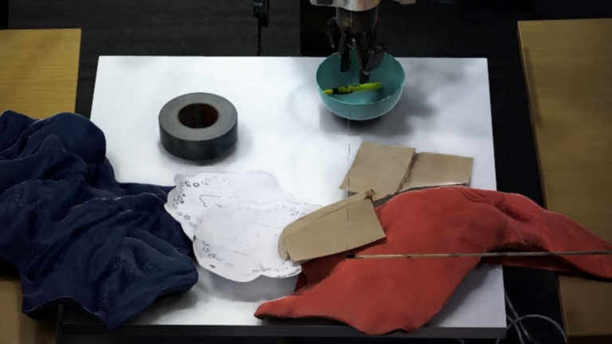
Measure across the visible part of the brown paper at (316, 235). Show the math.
True size ≈ 18.2 cm
Edges: (278, 250), (376, 213)
Apparent size = √((376 - 278)² + (250 - 213)²) = 105 px
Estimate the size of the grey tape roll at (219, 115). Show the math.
True size ≈ 14.6 cm
Edges: (159, 126), (238, 126)
Apparent size = 238 - 159 = 79 px
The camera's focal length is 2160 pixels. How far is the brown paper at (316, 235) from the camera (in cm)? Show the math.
Distance from the camera = focal length · true size / apparent size = 2160 · 18.2 / 105 = 374.4 cm
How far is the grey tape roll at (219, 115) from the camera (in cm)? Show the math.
Distance from the camera = focal length · true size / apparent size = 2160 · 14.6 / 79 = 399.2 cm
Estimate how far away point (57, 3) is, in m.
5.611
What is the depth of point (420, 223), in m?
3.722
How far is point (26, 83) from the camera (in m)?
4.165
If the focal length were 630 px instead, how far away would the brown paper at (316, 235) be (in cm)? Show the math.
Distance from the camera = focal length · true size / apparent size = 630 · 18.2 / 105 = 109.2 cm
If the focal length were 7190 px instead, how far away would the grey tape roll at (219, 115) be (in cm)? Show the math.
Distance from the camera = focal length · true size / apparent size = 7190 · 14.6 / 79 = 1328.8 cm
